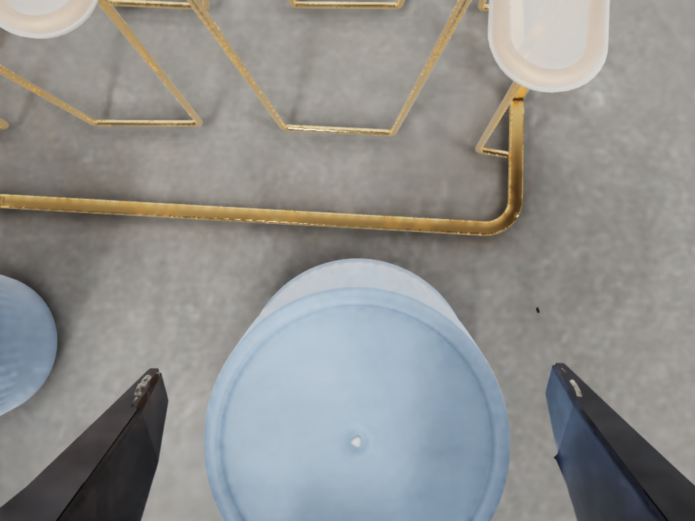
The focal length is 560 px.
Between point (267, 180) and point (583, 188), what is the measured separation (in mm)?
132

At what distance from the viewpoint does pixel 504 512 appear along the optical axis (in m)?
0.22

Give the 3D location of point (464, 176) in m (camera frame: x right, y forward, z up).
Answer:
(0.049, 0.236, 0.035)

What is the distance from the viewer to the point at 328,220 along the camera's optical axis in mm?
231

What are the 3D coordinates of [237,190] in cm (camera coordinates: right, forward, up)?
(-4.6, 23.7, 3.0)

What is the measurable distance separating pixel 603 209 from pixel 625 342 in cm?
5.5

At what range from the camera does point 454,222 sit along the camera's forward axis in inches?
9.06

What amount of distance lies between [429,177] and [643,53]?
0.11 m

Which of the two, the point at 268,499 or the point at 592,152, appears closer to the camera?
the point at 268,499

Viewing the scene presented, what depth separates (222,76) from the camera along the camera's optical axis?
0.790 feet

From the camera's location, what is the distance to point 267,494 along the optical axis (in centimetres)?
10.2

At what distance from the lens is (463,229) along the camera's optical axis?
0.23m

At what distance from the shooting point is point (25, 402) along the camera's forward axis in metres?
0.23

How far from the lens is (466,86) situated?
23.9 centimetres

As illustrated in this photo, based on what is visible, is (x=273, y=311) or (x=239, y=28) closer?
(x=273, y=311)

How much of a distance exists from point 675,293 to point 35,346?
0.25 meters
